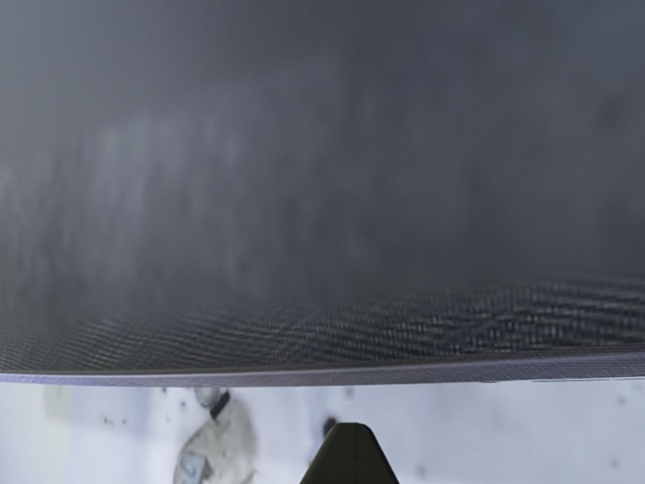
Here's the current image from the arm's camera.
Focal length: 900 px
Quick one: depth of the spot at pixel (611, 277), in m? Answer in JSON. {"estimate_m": 0.080}
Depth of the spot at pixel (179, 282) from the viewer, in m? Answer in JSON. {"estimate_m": 0.128}
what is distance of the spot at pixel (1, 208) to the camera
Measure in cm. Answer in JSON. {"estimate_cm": 17.2}
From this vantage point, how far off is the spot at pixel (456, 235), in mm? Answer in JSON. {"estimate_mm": 91}
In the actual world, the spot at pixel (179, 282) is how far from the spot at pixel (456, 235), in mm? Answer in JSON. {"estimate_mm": 50}
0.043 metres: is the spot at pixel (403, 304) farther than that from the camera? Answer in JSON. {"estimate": true}
